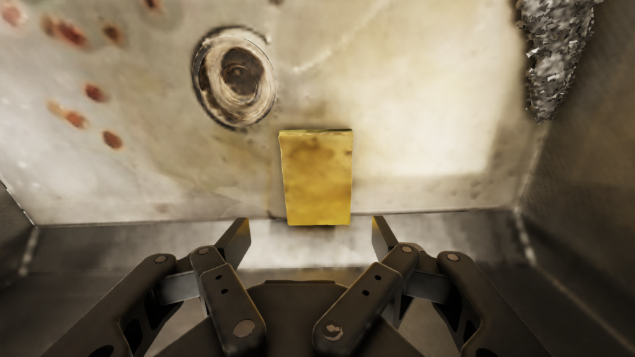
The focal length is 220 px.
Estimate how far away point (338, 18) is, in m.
0.180
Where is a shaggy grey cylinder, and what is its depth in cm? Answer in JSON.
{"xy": [563, 34], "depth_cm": 16.2}
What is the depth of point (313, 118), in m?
0.214
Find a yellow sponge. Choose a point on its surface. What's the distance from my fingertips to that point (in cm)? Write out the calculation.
Where the fingertips would meet: pixel (311, 220), depth ≈ 16.4 cm
Yellow sponge: pixel (322, 193), depth ≈ 22.6 cm
Ahead = object depth - fingertip depth = 22.6 - 16.4 = 6.2 cm
Right of the fingertips ≈ 1.0 cm
Down from the fingertips ≈ -1.6 cm
Straight-line distance = √(ahead² + right² + down²) = √(6.2² + 1.0² + (-1.6)²) = 6.5 cm
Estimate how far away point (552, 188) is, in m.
0.208
